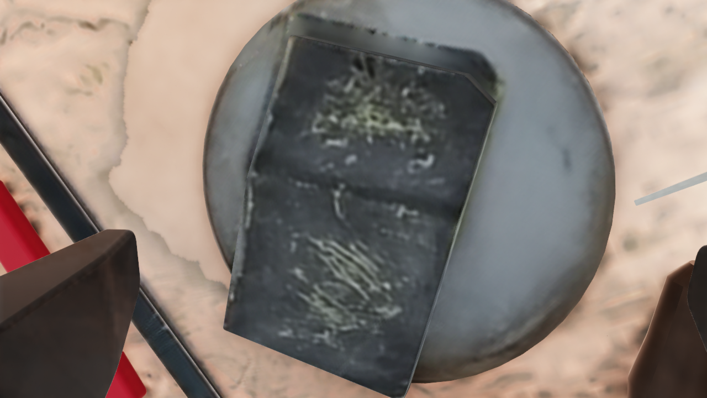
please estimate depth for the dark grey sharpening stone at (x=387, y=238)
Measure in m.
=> Roughly 0.229 m from the viewpoint.
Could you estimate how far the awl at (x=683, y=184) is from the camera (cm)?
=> 21.1 cm, roughly.
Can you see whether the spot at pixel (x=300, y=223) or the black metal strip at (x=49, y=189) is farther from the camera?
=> The more distant is the black metal strip at (x=49, y=189).
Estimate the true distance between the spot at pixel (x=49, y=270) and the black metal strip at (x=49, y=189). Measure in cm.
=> Close to 20.2 cm.
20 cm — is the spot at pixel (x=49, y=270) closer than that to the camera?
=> yes
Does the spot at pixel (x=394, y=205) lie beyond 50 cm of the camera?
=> no
